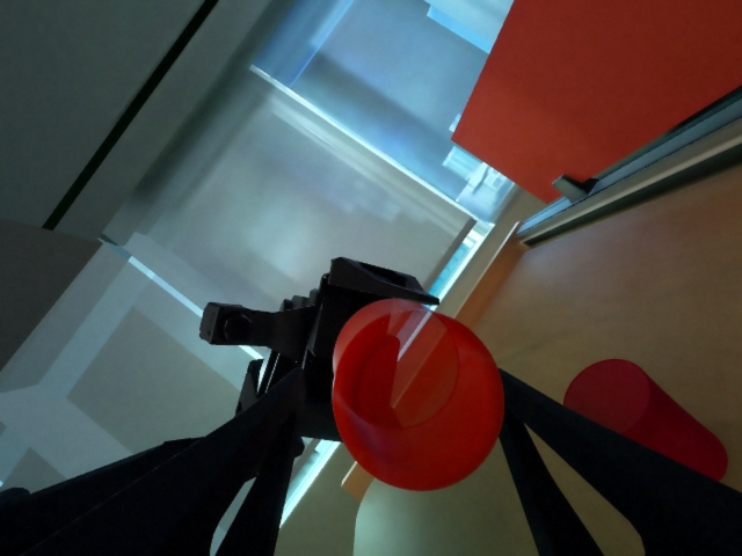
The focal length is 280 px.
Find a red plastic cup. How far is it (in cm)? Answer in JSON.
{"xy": [436, 434], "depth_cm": 8.5}
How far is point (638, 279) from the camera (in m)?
0.401
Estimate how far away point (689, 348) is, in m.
0.284
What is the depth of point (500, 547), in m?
0.328
